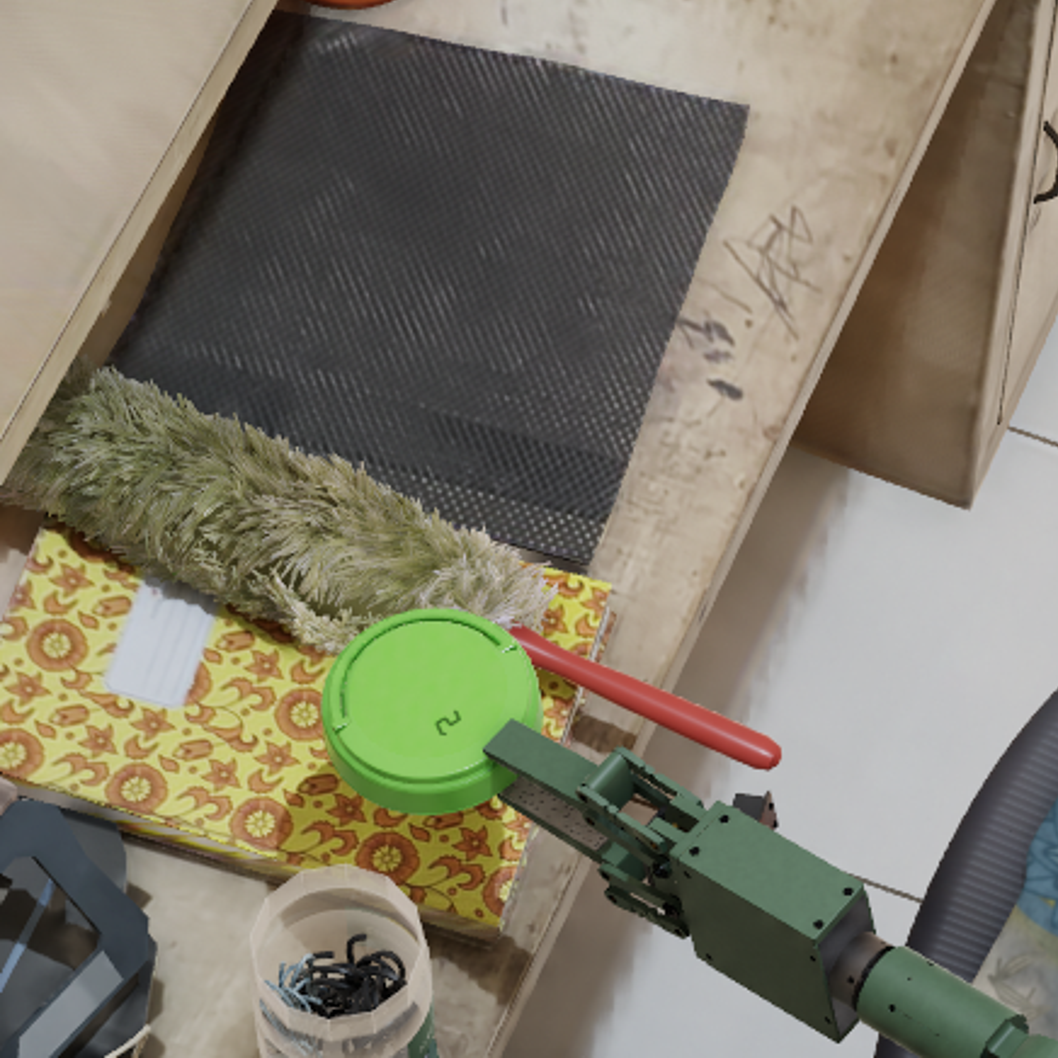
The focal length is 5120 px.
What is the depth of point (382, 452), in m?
2.921
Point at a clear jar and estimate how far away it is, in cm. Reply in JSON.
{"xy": [333, 971], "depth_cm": 267.1}
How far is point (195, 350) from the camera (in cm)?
295.1
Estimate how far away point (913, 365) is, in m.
3.738
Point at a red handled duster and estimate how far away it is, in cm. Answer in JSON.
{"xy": [241, 539], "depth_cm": 279.0}
